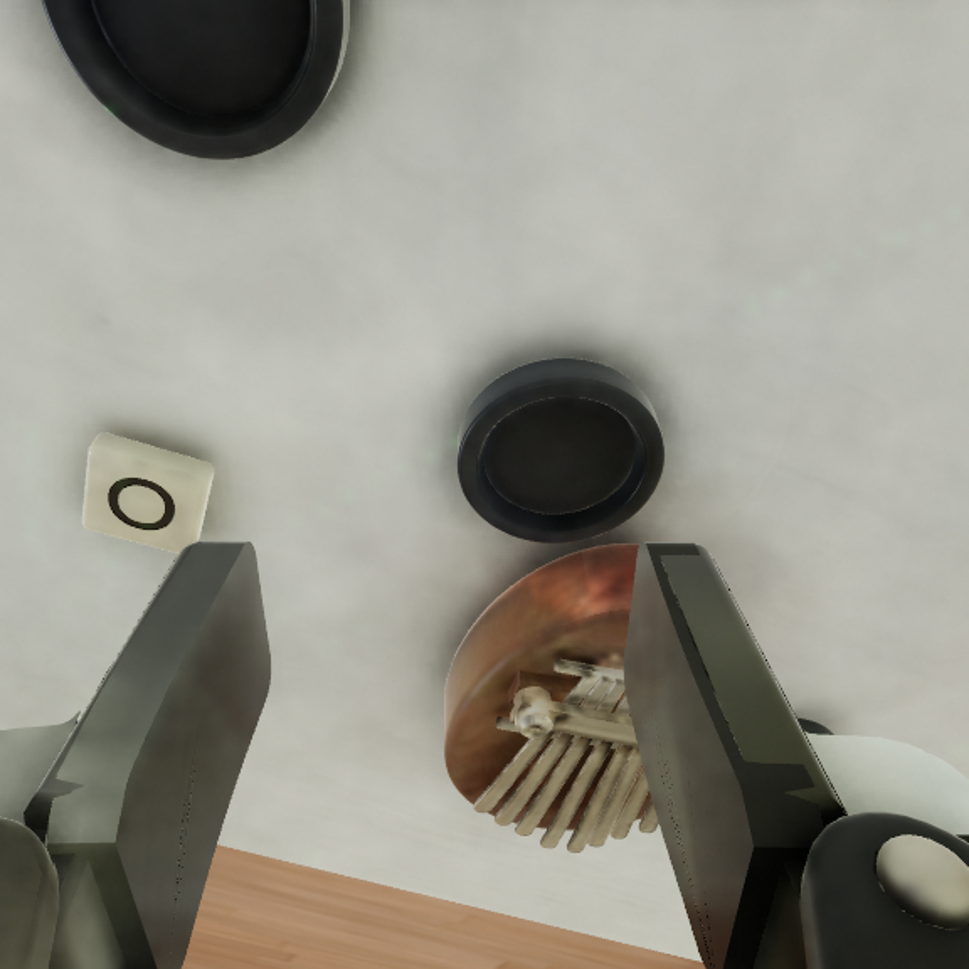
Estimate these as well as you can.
Input: Do the fingers need to come up or go down in the wrist cam's view to aim at the spot at x=229, y=224? Tell me briefly.
Output: Looks like up.
Input: To point the jaws dead-on at the spot at x=868, y=234, how much should they move horizontally and vertically in the tool frame, in centimetres? Round it. Answer in a sentence.
Output: You'd go 6 cm right and 4 cm up.
Input: if the hand moves 1 cm straight ahead, does it still fall short of the spot at x=868, y=234
Answer yes or no.
Output: yes
Input: Tell me how much farther the gripper must advance to line up with the spot at x=229, y=224. Give it in centimetres. Round it. Answer in a sentence.
Output: The spot at x=229, y=224 is 3 cm ahead.
Input: Does the hand have to go higher or lower in its camera image to point at the spot at x=352, y=700? Tell me briefly.
Output: Down, in the camera frame.
Input: Robot self-check: advance 7.9 cm in gripper direction; still short of the black round cap @ x=562, y=424? Answer yes or no.
Output: no
Input: Does reaching the black round cap @ x=562, y=424 mean moving the hand left or right? Tell me briefly.
Output: Right, no doubt.
Input: Side of the spot at x=229, y=224 with respect to the end effector: left or right? Answer in a sentence.
Output: The answer is left.
